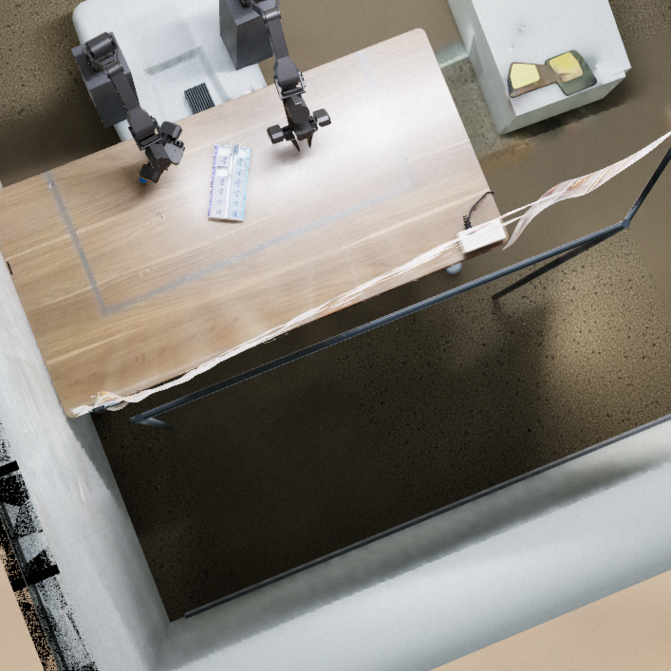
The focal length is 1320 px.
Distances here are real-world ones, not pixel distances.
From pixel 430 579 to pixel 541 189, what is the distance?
2050mm

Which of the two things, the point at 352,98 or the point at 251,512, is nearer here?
the point at 352,98

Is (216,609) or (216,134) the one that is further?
(216,609)

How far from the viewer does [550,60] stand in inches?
185.71

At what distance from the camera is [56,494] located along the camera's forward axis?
3.165 m

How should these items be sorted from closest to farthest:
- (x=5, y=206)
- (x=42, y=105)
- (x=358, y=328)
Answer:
1. (x=358, y=328)
2. (x=5, y=206)
3. (x=42, y=105)

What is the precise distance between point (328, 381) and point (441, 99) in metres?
1.233

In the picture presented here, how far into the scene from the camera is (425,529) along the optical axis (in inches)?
178.15

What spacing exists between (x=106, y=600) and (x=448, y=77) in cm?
256.9

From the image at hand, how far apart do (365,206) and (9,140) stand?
5.123ft

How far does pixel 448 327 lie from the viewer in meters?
4.937

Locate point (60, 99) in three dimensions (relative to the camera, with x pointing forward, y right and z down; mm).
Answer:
(4895, -1029, -884)

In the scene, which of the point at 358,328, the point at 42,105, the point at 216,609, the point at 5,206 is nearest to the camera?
the point at 358,328

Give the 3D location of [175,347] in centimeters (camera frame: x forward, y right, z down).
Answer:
(399.9, -48.9, 3.8)

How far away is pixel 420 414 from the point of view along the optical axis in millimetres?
4902

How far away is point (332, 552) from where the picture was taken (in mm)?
4815

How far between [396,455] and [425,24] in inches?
64.32

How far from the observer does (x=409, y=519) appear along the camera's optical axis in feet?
15.966

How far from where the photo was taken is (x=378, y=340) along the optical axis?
4.913m

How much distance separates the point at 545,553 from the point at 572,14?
2357 mm

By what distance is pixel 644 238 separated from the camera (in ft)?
16.481

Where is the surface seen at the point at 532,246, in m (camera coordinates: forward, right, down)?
(4.988, 0.741, -0.335)

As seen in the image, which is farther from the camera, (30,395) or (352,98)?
(352,98)
